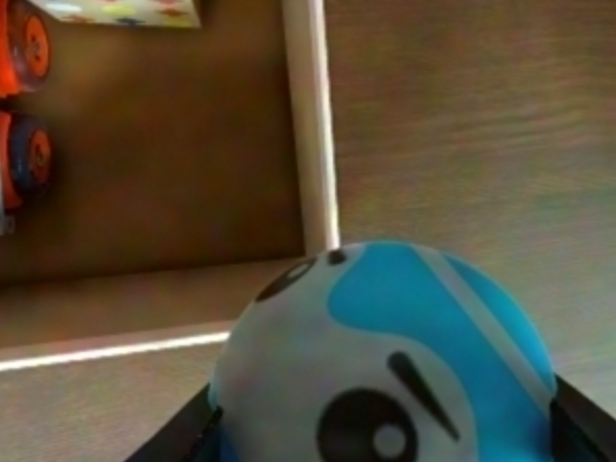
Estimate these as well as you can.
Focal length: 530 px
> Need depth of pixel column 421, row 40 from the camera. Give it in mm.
Depth: 260 mm.
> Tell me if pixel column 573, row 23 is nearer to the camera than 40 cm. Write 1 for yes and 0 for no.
1
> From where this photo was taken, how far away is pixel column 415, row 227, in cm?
Pixel column 415, row 227 sits about 27.4 cm away.
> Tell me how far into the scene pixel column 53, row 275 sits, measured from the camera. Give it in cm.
26.1 cm or so.
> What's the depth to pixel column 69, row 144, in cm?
It's 25.3 cm away.
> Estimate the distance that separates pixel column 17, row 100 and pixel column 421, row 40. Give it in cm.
18.0 cm or so.
